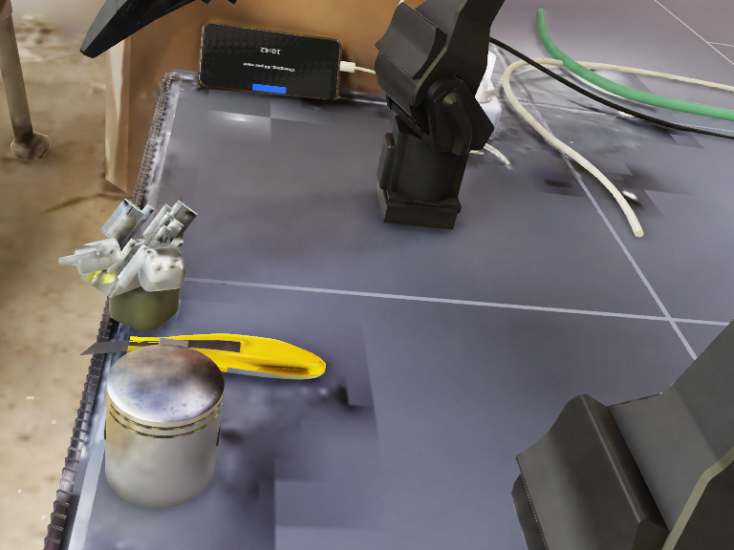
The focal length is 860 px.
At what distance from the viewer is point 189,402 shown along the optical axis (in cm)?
41.8

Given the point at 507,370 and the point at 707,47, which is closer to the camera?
the point at 507,370

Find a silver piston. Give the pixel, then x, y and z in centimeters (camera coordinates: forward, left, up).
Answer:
[145, 400], at (41.3, 10.7, -6.1)

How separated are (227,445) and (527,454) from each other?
8.70 inches

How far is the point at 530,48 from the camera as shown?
121.6 centimetres

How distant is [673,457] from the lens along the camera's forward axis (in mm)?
272

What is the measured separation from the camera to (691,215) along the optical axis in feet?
2.790

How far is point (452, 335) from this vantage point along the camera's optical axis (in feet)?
2.009

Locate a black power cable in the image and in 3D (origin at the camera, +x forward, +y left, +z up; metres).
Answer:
[494, 41], at (1.007, -0.150, 0.275)

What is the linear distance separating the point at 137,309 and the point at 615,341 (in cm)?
34.9

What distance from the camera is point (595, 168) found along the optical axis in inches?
34.85

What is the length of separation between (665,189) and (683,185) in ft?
0.100

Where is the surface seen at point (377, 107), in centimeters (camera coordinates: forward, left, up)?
(93.6, -1.1, 18.3)

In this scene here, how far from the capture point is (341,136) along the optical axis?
33.80 inches

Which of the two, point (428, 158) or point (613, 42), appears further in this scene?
point (613, 42)

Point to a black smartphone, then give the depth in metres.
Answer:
(269, 74), 0.906 metres

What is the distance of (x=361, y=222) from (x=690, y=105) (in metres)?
0.584

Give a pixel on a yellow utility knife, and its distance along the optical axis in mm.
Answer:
(256,355), 531 mm

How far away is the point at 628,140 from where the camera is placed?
0.987m

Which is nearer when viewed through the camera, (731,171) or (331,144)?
(331,144)

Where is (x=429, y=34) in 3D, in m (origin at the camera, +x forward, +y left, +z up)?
(0.629, -0.046, 0.177)
